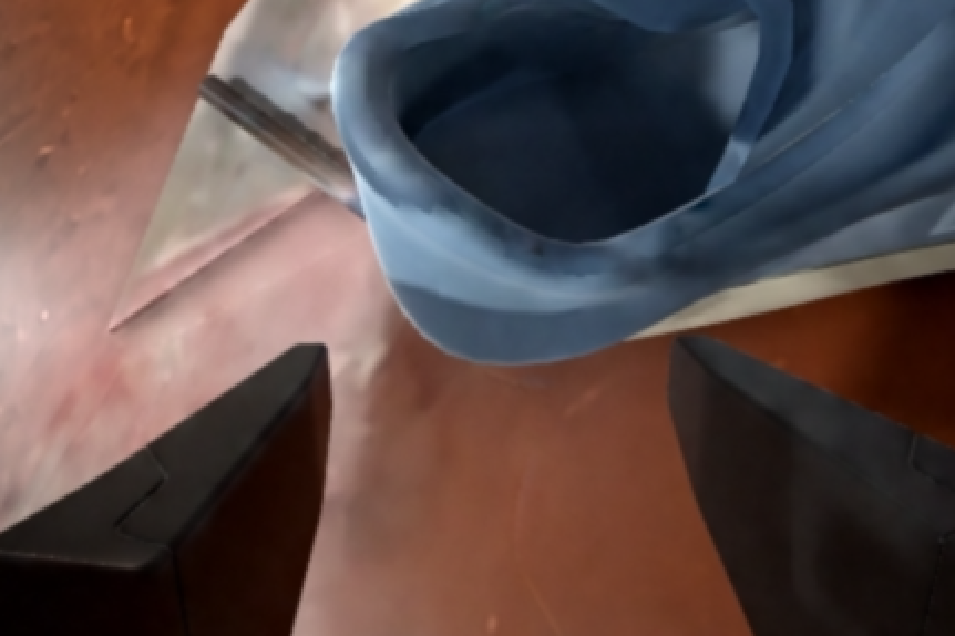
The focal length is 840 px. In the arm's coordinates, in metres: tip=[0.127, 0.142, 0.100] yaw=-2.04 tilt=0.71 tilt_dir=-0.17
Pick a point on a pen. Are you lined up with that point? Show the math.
Pen: pixel (322, 171)
Spot straight below the gripper: (584, 445)
Error right in the picture ≈ -0.074 m
Error up in the picture ≈ 0.085 m
Picture right, in the arm's axes = (cos(yaw), sin(yaw)) = (cos(-2.04), sin(-2.04)) = (-0.452, -0.892)
Picture up, in the arm's axes = (-sin(yaw), cos(yaw)) = (0.892, -0.452)
Move = error right × picture right + error up × picture up = -0.074 × (-0.452, -0.892) + 0.085 × (0.892, -0.452) = (0.109, 0.028) m
Target = tip + move = (0.127, 0.142) + (0.109, 0.028) = (0.236, 0.170) m
Length of the move = √(0.109² + 0.028²) = 0.113 m
Lined up (within 0.02 m)? 0.113 ≥ 0.02, so no
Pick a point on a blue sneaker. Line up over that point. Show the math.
Blue sneaker: pixel (603, 142)
Spot straight below the gripper: (584, 445)
Error right in the picture ≈ 0.014 m
Error up in the picture ≈ 0.072 m
Picture right, in the arm's axes = (cos(yaw), sin(yaw)) = (cos(-2.04), sin(-2.04)) = (-0.452, -0.892)
Picture up, in the arm's axes = (-sin(yaw), cos(yaw)) = (0.892, -0.452)
Move = error right × picture right + error up × picture up = 0.014 × (-0.452, -0.892) + 0.072 × (0.892, -0.452) = (0.058, -0.045) m
Target = tip + move = (0.127, 0.142) + (0.058, -0.045) = (0.185, 0.097) m
Length of the move = √(0.058² + (-0.045)²) = 0.073 m
Lined up before moving (within 0.02 m)? 0.073 ≥ 0.02, so no
